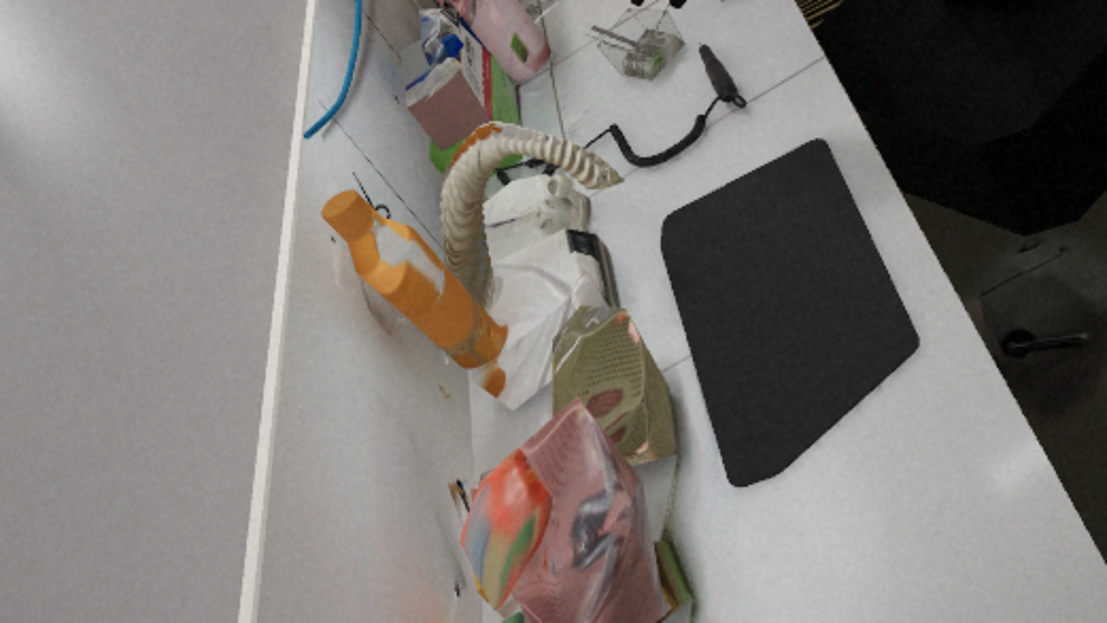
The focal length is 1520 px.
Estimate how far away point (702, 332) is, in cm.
185.8
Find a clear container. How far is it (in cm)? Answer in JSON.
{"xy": [640, 28], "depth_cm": 242.0}
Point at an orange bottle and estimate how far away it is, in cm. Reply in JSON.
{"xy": [443, 298], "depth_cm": 185.7}
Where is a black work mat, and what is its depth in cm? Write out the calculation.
Location: (768, 373)
Edges: (690, 356), (883, 265)
Apparent span = sqrt((883 - 690)^2 + (356 - 265)^2) = 213 px
Real span: about 25.6 cm
Distance from the camera = focal length * real span / apparent span = 1520 * 25.6 / 213 = 182.7 cm
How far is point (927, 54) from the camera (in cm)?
256.2
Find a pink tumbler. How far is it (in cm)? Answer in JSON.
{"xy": [511, 26], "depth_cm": 252.4}
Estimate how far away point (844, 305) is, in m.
1.75
